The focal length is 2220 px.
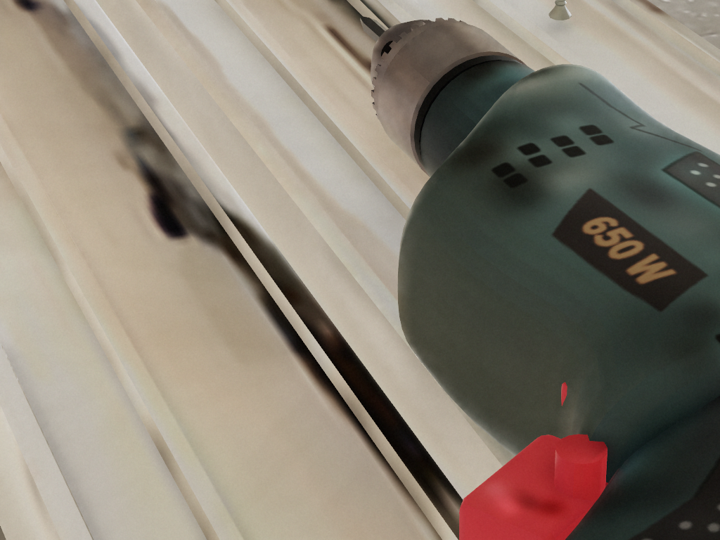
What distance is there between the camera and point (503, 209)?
0.481 metres

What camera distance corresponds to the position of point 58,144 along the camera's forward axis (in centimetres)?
65.6

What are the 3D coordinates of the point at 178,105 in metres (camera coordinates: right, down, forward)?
(-0.059, -0.053, 0.721)

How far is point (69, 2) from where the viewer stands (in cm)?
74.6

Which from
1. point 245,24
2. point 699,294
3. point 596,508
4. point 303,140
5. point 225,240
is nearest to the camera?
point 596,508

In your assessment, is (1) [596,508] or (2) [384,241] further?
(2) [384,241]

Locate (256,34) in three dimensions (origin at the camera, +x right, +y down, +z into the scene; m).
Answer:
(-0.034, -0.076, 0.718)

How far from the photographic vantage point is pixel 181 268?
0.590 meters

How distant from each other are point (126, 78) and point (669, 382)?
12.05 inches

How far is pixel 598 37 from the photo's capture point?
72.5 centimetres

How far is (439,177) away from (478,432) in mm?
62

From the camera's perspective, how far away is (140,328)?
563 millimetres

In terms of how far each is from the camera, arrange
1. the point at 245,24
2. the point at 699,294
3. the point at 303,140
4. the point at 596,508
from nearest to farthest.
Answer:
the point at 596,508 < the point at 699,294 < the point at 303,140 < the point at 245,24

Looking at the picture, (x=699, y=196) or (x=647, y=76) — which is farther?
(x=647, y=76)

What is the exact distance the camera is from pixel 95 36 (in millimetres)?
720

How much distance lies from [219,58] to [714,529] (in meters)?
0.348

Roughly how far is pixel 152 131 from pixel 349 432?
0.174 metres

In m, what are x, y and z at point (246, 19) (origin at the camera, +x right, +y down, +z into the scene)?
(-0.037, -0.082, 0.729)

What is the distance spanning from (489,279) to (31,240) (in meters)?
0.177

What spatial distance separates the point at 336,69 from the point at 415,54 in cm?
12.3

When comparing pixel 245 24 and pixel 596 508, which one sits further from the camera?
pixel 245 24

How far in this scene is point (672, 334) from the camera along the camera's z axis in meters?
0.434

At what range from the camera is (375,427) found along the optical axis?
51.7 cm
